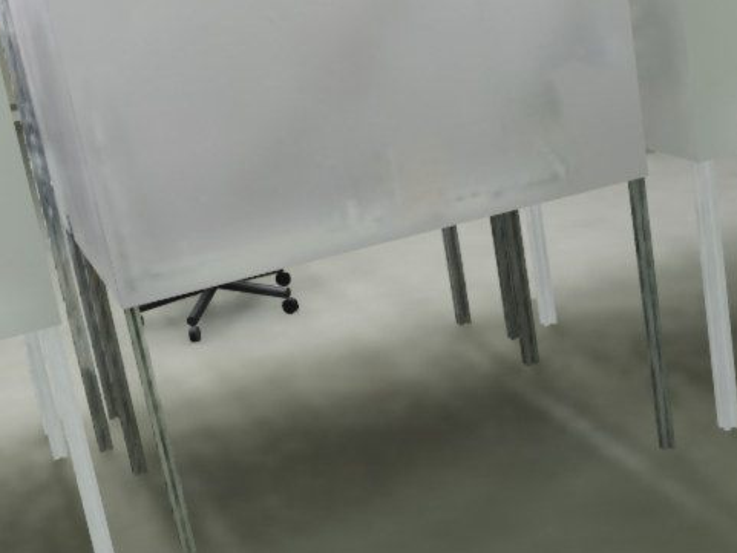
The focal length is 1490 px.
Q: Distance, the surface at (512, 75) to the surface at (72, 31)?
A: About 0.97 m.
Q: Estimate the distance between the camera and the surface at (160, 42).
A: About 3.07 m.
Q: What is the depth value of the surface at (417, 215)?
A: About 3.34 m.
Q: distance from camera to the surface at (527, 20)?
A: About 3.32 m.
Q: Is distance camera to the surface at (512, 75) smaller than 5.3 m? Write 1 for yes and 0 for no.
A: 1
Q: please estimate depth for the surface at (137, 448)
A: About 4.08 m.
Q: How far apart, point to point, are the surface at (160, 42) and the surface at (527, 20)?
A: About 0.82 m.
